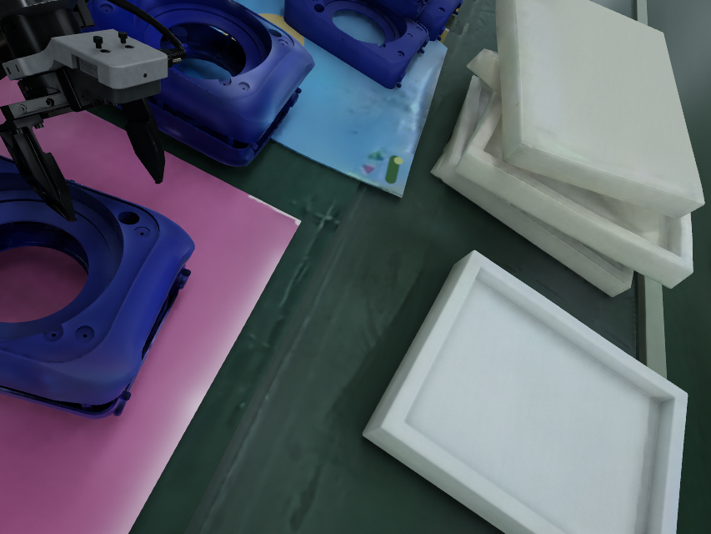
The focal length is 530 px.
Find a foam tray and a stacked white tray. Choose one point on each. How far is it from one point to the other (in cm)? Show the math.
Foam tray: pixel (515, 383), depth ≈ 64.0 cm
Stacked white tray: pixel (561, 124), depth ≈ 69.0 cm
Offset in the image plane ≈ 33.3 cm
Depth offset = 69.0 - 64.0 = 5.0 cm
Distance = √(offset in the image plane² + depth offset²) = √(33.3² + 5.0²) = 33.7 cm
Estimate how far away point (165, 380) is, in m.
0.501
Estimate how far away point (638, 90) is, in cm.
78.7
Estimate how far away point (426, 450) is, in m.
0.527
